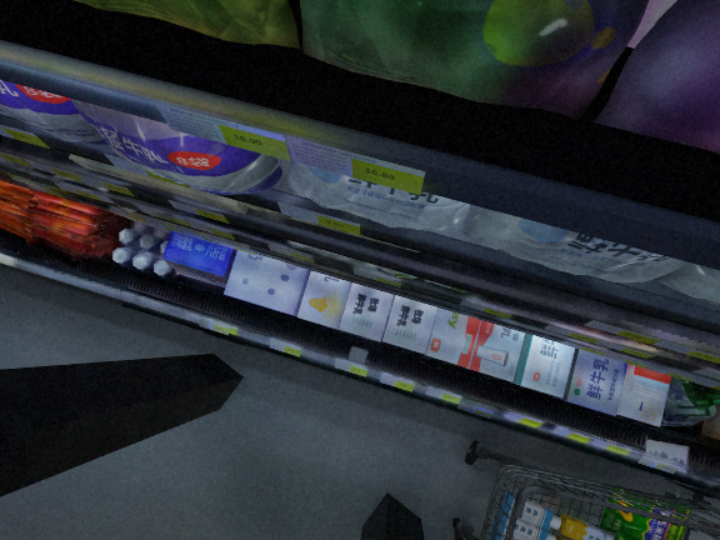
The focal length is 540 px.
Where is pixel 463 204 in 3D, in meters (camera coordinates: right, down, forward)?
(0.086, -0.055, 0.453)

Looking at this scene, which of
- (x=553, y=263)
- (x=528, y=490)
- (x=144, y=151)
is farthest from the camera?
(x=528, y=490)

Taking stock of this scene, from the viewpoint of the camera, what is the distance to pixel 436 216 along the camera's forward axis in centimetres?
47.8

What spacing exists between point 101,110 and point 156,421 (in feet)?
3.488

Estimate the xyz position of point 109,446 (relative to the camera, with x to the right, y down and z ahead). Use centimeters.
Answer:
(-53.0, 37.4, 112.4)

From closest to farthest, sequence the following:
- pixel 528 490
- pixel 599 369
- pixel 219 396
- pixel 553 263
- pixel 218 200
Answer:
1. pixel 553 263
2. pixel 218 200
3. pixel 528 490
4. pixel 599 369
5. pixel 219 396

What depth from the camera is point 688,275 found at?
19.12 inches

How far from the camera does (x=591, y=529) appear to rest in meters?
1.384

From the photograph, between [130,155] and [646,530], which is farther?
[646,530]

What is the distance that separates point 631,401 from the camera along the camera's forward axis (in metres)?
1.328

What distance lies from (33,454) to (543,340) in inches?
42.24

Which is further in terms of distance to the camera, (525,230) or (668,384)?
(668,384)

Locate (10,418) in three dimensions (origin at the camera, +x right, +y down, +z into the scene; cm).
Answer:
(-52.3, 22.2, 79.1)

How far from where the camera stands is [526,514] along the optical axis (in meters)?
1.382

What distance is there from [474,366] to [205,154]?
3.455 ft

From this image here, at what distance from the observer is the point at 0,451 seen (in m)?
0.786

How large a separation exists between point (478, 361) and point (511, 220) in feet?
3.125

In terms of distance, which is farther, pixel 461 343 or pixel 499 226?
pixel 461 343

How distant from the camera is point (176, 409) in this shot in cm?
139.9

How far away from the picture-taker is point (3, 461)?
2.571 feet

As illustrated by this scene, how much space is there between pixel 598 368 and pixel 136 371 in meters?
1.102

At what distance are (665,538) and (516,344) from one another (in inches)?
24.95

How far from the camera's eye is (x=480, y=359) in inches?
53.14
